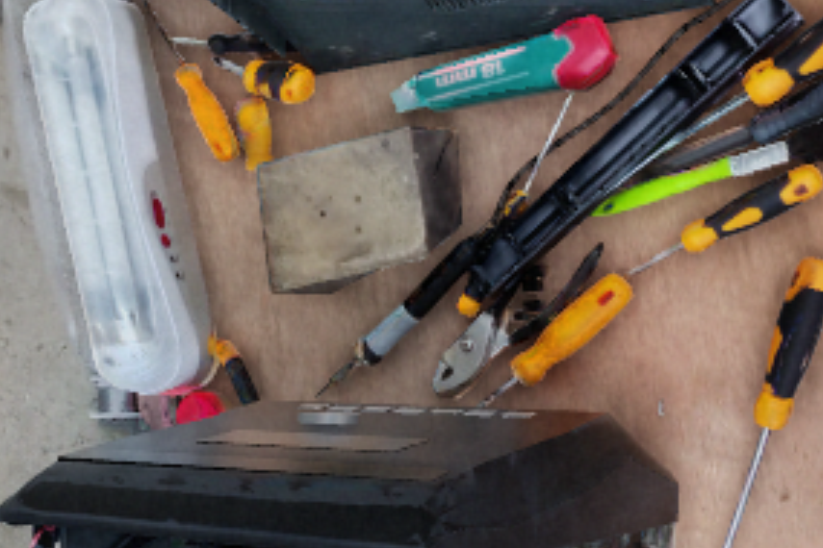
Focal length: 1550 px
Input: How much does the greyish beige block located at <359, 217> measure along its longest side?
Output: 5.4 inches.
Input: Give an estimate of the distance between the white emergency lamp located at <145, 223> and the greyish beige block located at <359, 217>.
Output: 7.5 inches.
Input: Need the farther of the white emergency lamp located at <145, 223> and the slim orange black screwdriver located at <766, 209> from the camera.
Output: The white emergency lamp.
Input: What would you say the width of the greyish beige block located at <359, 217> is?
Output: 3.4 inches.
